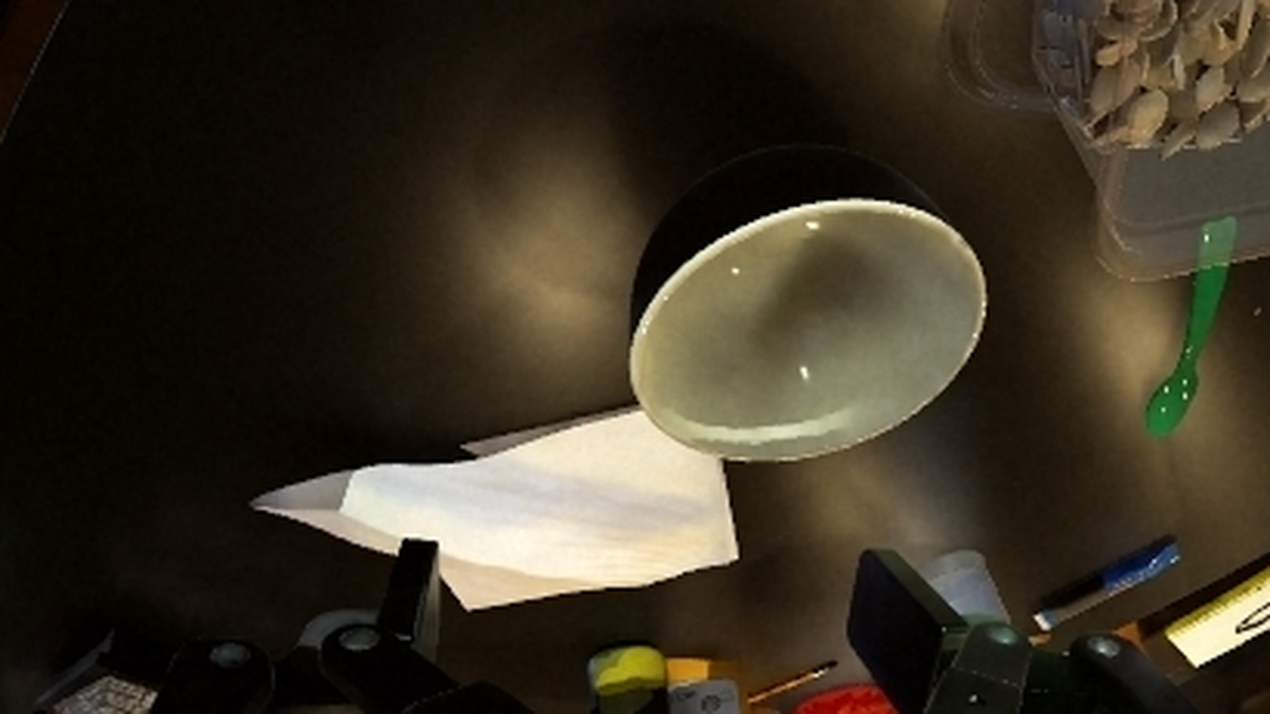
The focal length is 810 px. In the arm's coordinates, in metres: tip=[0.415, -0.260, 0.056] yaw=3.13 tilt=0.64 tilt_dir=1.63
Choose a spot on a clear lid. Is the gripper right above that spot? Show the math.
Clear lid: at (999, 32)
Spot straight below the gripper: (593, 175)
Offset right in the picture ~ 0.120 m
Offset up in the picture ~ 0.071 m
Picture right, in the arm's axes = (cos(yaw), sin(yaw)) = (cos(3.13), sin(3.13)) = (-1.000, 0.012)
Picture up, in the arm's axes = (-sin(yaw), cos(yaw)) = (-0.012, -1.000)
Move = offset right * picture right + offset up * picture up = 0.120 * (-1.000, 0.012) + 0.071 * (-0.012, -1.000) = (-0.121, -0.070) m
Target = tip + move = (0.415, -0.260) + (-0.121, -0.070) = (0.294, -0.330) m
Distance to move = sqrt((-0.121)**2 + (-0.070)**2) = 0.140 m
Lined up (within 0.02 m)? 0.140 >= 0.02, so no
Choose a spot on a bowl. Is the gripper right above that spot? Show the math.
Bowl: at (774, 326)
Spot straight below the gripper: (593, 175)
Offset right in the picture ~ 0.070 m
Offset up in the picture ~ -0.048 m
Picture right, in the arm's axes = (cos(yaw), sin(yaw)) = (cos(3.13), sin(3.13)) = (-1.000, 0.012)
Picture up, in the arm's axes = (-sin(yaw), cos(yaw)) = (-0.012, -1.000)
Move = offset right * picture right + offset up * picture up = 0.070 * (-1.000, 0.012) + (-0.048) * (-0.012, -1.000) = (-0.069, 0.049) m
Target = tip + move = (0.415, -0.260) + (-0.069, 0.049) = (0.346, -0.211) m
Distance to move = sqrt((-0.069)**2 + 0.049**2) = 0.085 m
Lined up (within 0.02 m)? 0.085 >= 0.02, so no
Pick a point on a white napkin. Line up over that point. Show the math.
White napkin: at (517, 511)
Spot straight below the gripper: (593, 175)
Offset right in the picture ~ -0.019 m
Offset up in the picture ~ -0.182 m
Picture right, in the arm's axes = (cos(yaw), sin(yaw)) = (cos(3.13), sin(3.13)) = (-1.000, 0.012)
Picture up, in the arm's axes = (-sin(yaw), cos(yaw)) = (-0.012, -1.000)
Move = offset right * picture right + offset up * picture up = -0.019 * (-1.000, 0.012) + (-0.182) * (-0.012, -1.000) = (0.021, 0.182) m
Target = tip + move = (0.415, -0.260) + (0.021, 0.182) = (0.436, -0.078) m
Distance to move = sqrt(0.021**2 + 0.182**2) = 0.183 m
Lined up before the move (within 0.02 m)? 0.183 >= 0.02, so no
